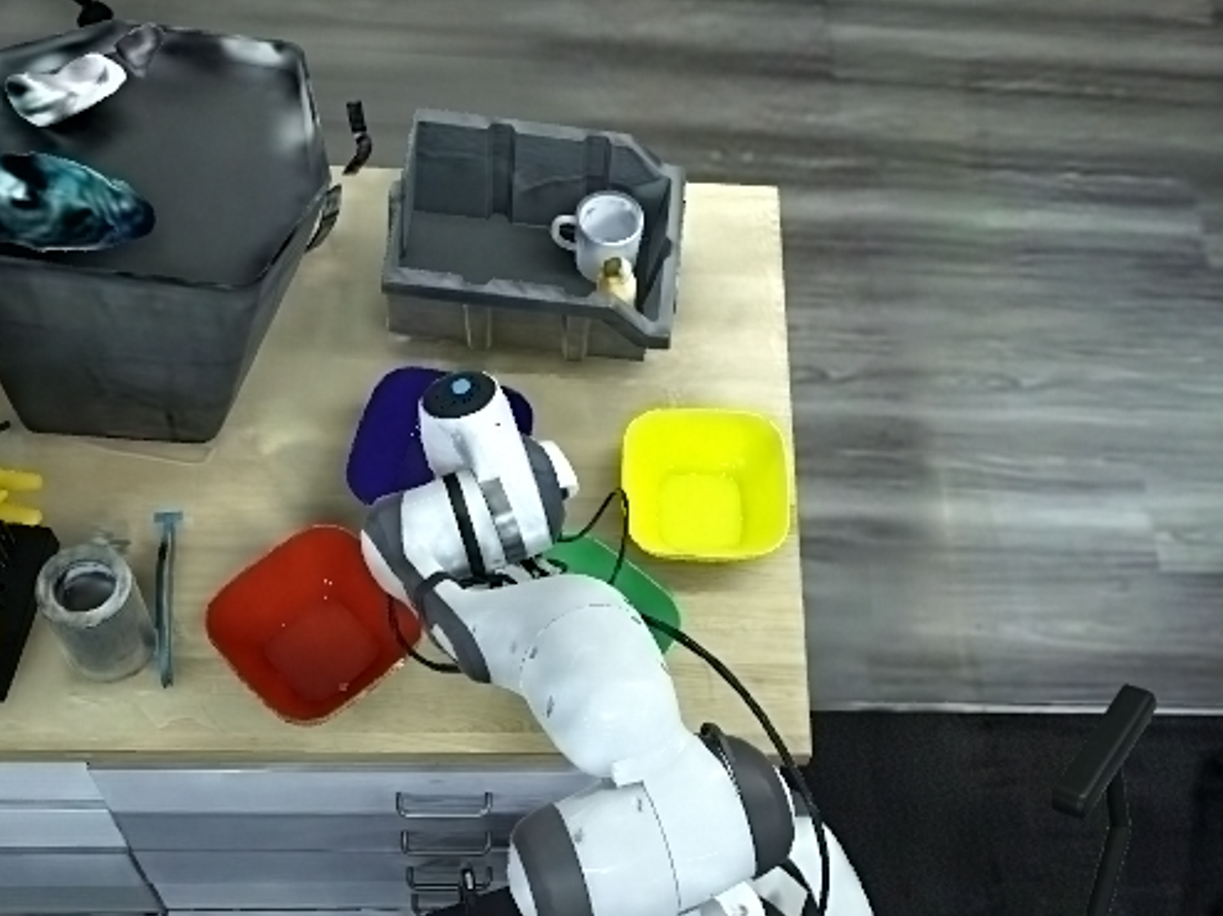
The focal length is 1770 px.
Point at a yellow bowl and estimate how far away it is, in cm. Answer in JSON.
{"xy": [711, 469], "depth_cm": 216.7}
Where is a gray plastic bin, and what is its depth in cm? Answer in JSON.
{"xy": [441, 206], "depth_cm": 229.5}
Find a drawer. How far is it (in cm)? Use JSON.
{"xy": [444, 790], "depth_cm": 204.5}
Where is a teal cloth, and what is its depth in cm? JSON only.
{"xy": [11, 186], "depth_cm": 183.2}
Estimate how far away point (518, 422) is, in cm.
211.8
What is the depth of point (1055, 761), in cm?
298.8
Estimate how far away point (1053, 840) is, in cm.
291.6
